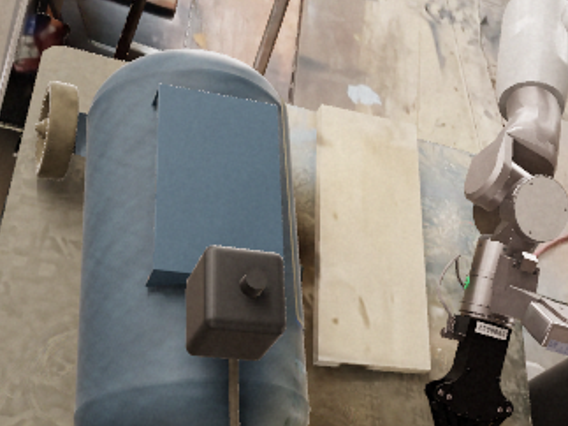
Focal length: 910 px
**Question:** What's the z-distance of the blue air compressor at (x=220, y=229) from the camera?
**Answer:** The range from the camera to the blue air compressor at (x=220, y=229) is 0.830 m.

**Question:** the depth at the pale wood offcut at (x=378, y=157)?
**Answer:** The pale wood offcut at (x=378, y=157) sits 1.310 m from the camera.

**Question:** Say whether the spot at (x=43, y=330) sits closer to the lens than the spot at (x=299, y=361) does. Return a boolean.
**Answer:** False

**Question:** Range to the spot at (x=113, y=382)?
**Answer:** The camera sees the spot at (x=113, y=382) at a depth of 0.789 m.

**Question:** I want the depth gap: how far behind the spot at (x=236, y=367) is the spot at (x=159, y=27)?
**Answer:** Compared with the spot at (x=236, y=367), the spot at (x=159, y=27) is farther from the lens by 1.492 m.

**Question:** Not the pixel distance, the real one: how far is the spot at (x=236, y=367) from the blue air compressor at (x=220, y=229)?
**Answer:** The 3D distance between the spot at (x=236, y=367) and the blue air compressor at (x=220, y=229) comes to 0.134 m.

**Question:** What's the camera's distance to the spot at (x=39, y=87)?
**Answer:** The spot at (x=39, y=87) sits 1.199 m from the camera.

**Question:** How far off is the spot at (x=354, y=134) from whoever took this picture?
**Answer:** From the lens, the spot at (x=354, y=134) is about 1.315 m away.

